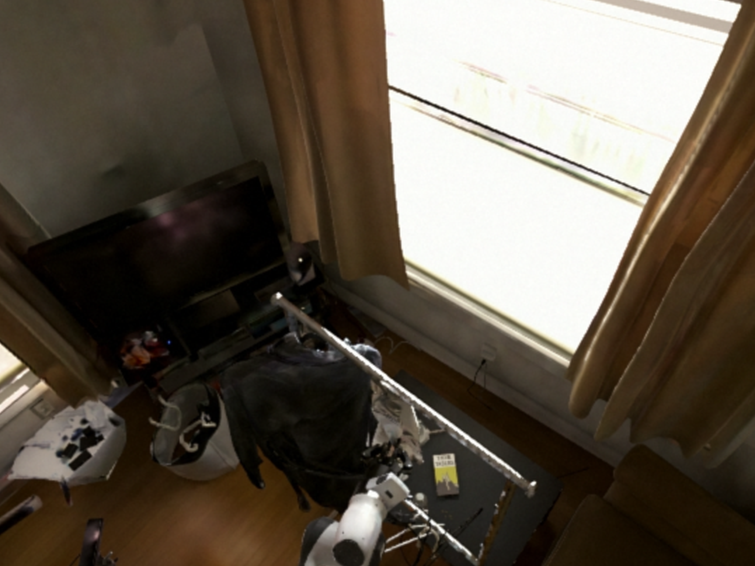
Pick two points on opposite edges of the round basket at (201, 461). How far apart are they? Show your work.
Physical size ≈ 47.8 cm
Edge pixels: (176, 389), (201, 480)
Size in the image = sqrt((201 - 176)^2 + (480 - 389)^2) = 94 px
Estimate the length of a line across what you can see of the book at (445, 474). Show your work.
Physical size ≈ 17.3 cm
Edge pixels: (443, 455), (448, 495)
Size in the image = sqrt((448 - 443)^2 + (495 - 455)^2) = 40 px
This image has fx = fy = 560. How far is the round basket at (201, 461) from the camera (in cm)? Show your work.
Depth = focal length * physical size / size in the image = 560 * 47.8 / 94 = 284.8 cm
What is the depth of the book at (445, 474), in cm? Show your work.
Depth = focal length * physical size / size in the image = 560 * 17.3 / 40 = 242.2 cm
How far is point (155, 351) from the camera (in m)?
2.559
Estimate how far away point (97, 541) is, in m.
1.419
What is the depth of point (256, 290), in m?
2.770
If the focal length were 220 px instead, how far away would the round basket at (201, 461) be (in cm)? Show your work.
Depth = focal length * physical size / size in the image = 220 * 47.8 / 94 = 111.9 cm
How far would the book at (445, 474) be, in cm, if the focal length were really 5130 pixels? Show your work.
Depth = focal length * physical size / size in the image = 5130 * 17.3 / 40 = 2218.7 cm
